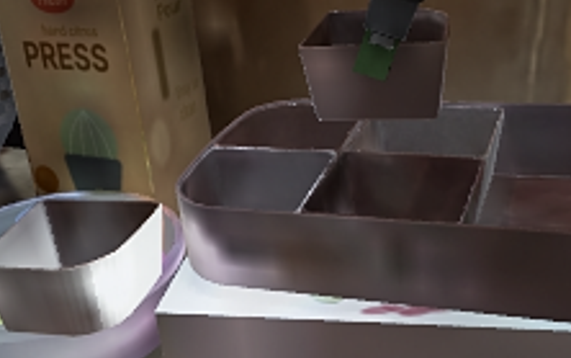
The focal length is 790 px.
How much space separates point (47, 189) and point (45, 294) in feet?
0.96

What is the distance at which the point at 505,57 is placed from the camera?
2.412 ft

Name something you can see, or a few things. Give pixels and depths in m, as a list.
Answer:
- brown insert (420, 75): 0.536 m
- low rectangular box (212, 356): 0.518 m

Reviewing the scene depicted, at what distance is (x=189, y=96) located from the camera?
76.4cm

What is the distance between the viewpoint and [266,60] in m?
0.82

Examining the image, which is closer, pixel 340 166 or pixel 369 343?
pixel 369 343

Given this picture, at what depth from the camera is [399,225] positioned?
470 millimetres

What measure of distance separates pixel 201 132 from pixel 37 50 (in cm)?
17.9

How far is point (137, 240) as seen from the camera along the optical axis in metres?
0.53

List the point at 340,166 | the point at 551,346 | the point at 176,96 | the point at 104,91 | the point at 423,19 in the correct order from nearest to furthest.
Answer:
1. the point at 551,346
2. the point at 340,166
3. the point at 423,19
4. the point at 104,91
5. the point at 176,96

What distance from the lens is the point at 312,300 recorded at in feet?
1.67

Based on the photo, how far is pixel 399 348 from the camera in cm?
48.8

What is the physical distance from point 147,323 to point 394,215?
0.20 meters

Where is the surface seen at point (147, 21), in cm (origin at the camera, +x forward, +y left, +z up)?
(68.9, 12.0, 13.7)

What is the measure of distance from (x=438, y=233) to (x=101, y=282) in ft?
0.70

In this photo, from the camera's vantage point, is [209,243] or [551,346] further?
[209,243]

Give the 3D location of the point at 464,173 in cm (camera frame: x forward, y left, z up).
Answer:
(55.2, -12.2, 0.3)

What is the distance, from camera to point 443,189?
0.56m
